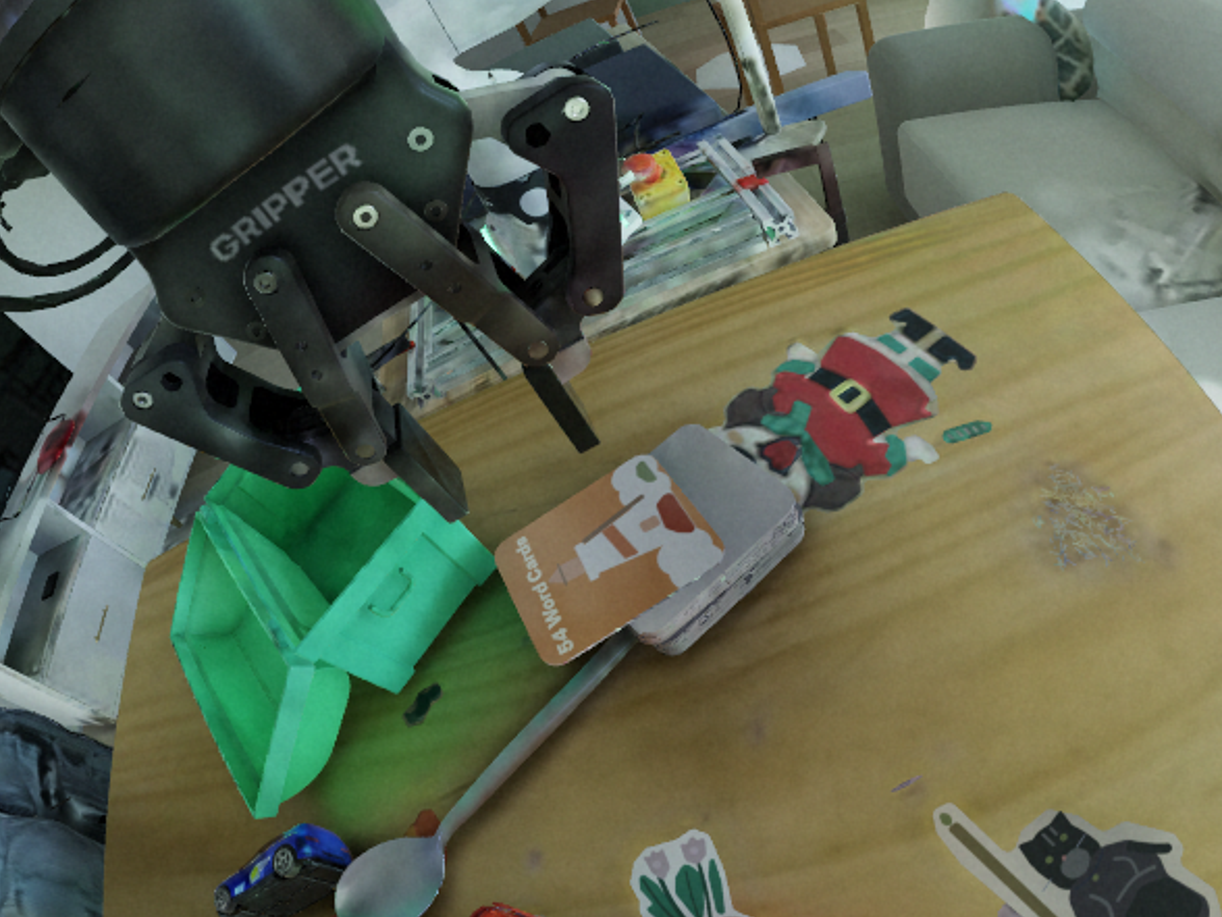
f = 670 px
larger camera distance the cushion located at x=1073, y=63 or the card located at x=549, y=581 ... The cushion.
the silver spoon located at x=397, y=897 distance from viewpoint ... 21.3 cm.
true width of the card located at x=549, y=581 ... 7.1 cm.
